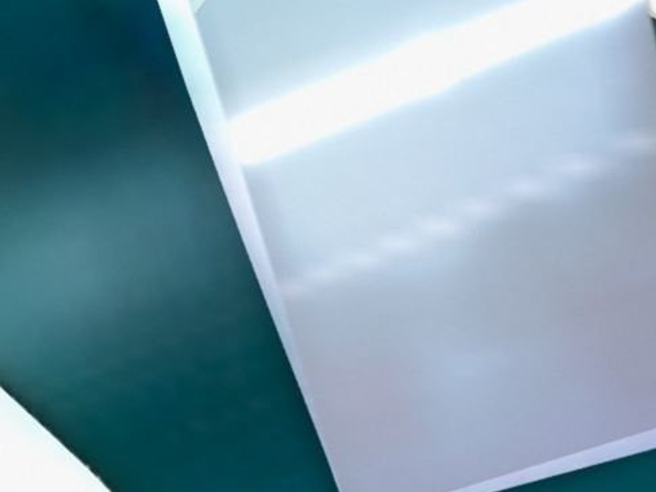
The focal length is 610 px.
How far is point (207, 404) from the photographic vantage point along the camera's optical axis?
0.256 m

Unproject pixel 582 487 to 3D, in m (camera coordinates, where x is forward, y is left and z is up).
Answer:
(0.261, -0.107, -0.101)

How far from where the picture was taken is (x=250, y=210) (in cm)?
22.6

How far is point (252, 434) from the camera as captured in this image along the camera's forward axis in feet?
0.846

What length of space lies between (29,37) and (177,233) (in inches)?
3.83

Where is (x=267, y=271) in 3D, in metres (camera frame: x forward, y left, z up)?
(0.230, 0.023, -0.009)

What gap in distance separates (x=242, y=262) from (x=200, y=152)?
4.8 cm

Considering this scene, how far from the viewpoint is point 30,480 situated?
25.7 centimetres

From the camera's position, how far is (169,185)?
24.6 cm

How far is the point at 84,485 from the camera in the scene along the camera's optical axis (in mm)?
258

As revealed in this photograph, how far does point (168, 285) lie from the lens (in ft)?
0.822

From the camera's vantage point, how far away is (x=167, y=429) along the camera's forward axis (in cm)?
25.8

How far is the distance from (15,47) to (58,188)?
58mm
